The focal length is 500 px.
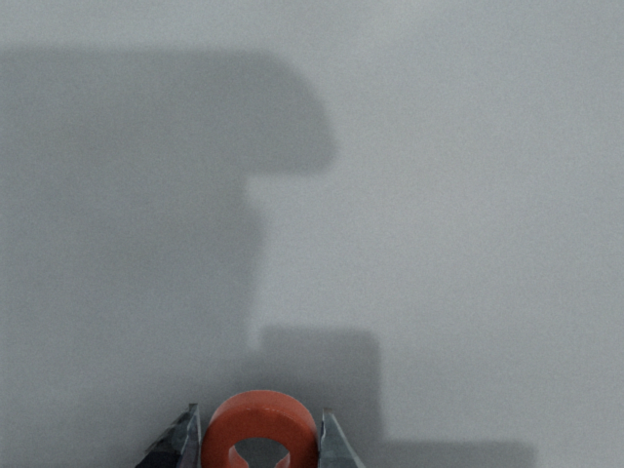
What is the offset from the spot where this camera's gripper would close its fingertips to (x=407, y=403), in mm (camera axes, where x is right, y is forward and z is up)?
(34, 20, -2)

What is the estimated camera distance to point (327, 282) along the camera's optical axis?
4.66 inches

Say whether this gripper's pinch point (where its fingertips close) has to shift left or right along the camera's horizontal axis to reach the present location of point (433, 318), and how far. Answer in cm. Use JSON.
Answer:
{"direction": "right", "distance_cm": 3.9}

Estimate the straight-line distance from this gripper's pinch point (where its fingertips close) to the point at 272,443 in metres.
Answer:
0.025

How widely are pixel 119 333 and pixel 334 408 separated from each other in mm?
56

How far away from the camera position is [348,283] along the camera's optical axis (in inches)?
4.66

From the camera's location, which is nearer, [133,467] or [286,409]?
[286,409]

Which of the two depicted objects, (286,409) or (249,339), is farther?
(249,339)

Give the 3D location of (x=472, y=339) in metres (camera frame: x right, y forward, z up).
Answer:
(0.039, 0.120, -0.026)

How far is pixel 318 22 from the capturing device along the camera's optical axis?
109 millimetres

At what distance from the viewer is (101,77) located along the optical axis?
0.366 ft

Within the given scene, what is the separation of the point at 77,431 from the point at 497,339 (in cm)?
10.7

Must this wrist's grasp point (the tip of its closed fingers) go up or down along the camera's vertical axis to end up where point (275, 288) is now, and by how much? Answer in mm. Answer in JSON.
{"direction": "up", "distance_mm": 27}

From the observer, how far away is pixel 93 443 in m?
0.126

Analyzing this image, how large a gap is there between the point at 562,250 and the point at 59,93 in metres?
0.121

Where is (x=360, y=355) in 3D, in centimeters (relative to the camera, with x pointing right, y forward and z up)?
(1.2, 12.1, -3.0)

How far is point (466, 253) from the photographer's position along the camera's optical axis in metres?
0.117

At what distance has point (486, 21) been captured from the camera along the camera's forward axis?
0.357 ft

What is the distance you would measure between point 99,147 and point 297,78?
4.8cm

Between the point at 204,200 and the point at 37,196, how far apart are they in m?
0.039

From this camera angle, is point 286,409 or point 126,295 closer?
point 286,409

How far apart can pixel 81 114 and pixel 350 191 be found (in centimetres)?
6.4

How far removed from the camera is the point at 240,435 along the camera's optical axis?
0.097 metres

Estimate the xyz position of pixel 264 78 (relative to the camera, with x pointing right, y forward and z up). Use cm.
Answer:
(-1.1, 11.1, 3.5)

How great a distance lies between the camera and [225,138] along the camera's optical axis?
0.372 ft
